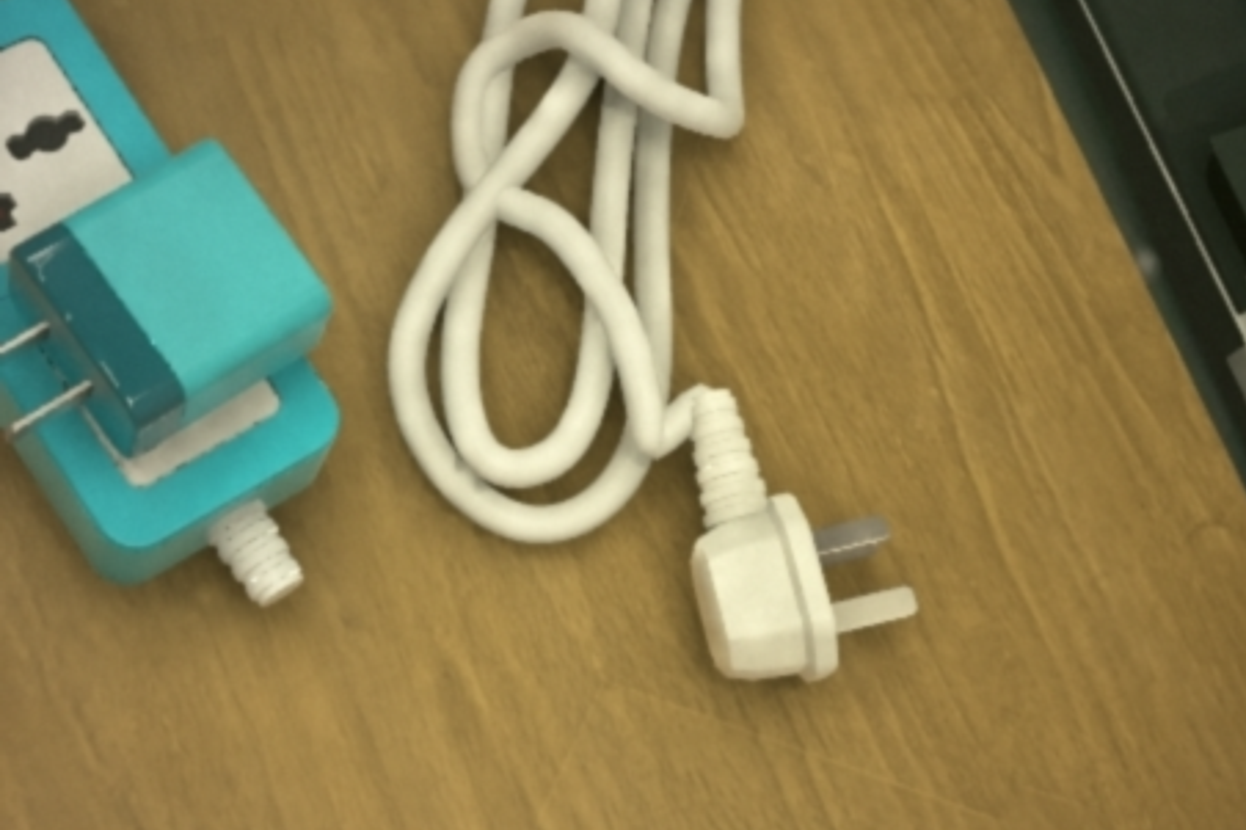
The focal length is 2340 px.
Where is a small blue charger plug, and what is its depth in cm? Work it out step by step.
Position in the image: (139, 312)
Endpoints: (73, 212), (200, 418)
Span in pixels = sqrt((200 - 73)^2 + (418 - 212)^2) = 242 px
Real span ≈ 4.2 cm
Depth = focal length * real span / span in pixels = 2340 * 4.2 / 242 = 40.6 cm
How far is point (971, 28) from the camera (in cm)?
53.5
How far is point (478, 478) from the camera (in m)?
0.460
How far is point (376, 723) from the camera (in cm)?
44.7
